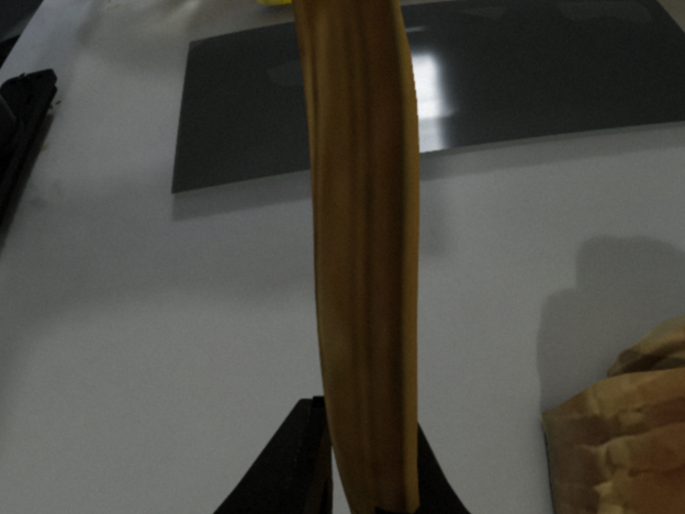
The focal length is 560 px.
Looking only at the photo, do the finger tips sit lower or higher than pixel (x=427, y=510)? higher
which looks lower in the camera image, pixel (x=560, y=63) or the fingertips the fingertips
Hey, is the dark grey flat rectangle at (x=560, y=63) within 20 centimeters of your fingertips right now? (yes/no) no
